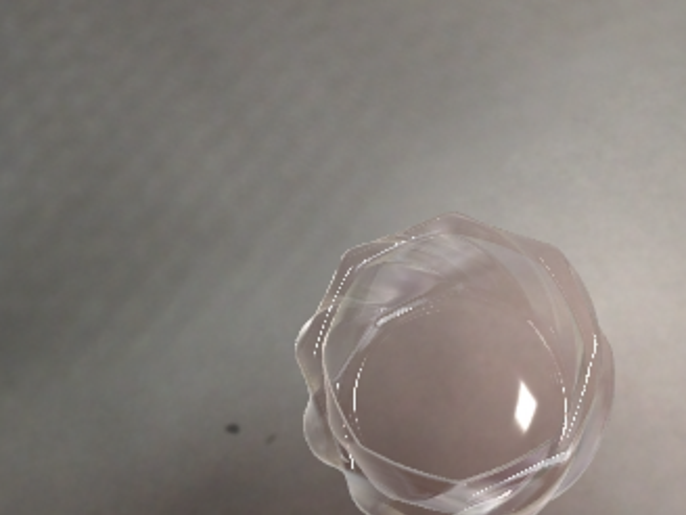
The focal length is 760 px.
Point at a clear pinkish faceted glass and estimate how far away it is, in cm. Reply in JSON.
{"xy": [479, 315], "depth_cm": 20.0}
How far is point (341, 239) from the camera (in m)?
0.216
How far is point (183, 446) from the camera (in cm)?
19.7
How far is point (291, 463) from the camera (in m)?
0.195
